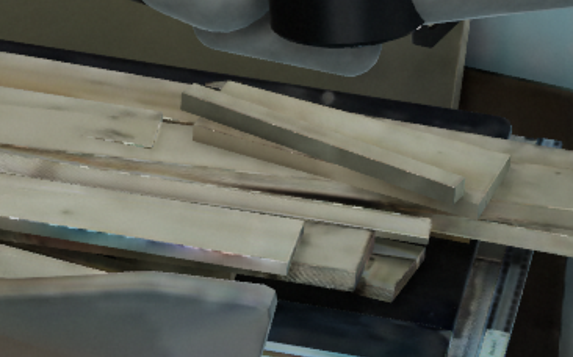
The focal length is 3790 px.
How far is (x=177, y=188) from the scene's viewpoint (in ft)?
9.517

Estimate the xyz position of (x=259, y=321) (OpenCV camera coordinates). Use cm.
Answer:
(-1.9, 9.8, 258.1)

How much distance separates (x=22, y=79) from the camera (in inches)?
122.33

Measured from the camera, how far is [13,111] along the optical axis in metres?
3.000

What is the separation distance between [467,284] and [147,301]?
422 mm

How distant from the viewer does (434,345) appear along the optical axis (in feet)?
9.340

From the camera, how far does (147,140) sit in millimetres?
2973

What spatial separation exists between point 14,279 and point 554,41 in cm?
83.8

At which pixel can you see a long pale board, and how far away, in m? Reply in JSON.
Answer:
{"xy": [110, 121], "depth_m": 2.997}

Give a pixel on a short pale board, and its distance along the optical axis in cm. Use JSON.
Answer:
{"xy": [193, 238], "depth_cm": 284.2}

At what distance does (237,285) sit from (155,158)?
14.83 inches

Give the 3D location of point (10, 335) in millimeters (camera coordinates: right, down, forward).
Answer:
(-192, 109, 2632)

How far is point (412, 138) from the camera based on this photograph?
2.979 metres

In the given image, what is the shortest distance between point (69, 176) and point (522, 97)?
54.1cm

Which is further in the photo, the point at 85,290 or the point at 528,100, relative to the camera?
the point at 528,100

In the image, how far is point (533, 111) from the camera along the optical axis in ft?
10.804

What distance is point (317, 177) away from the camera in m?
2.946

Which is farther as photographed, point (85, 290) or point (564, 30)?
point (564, 30)
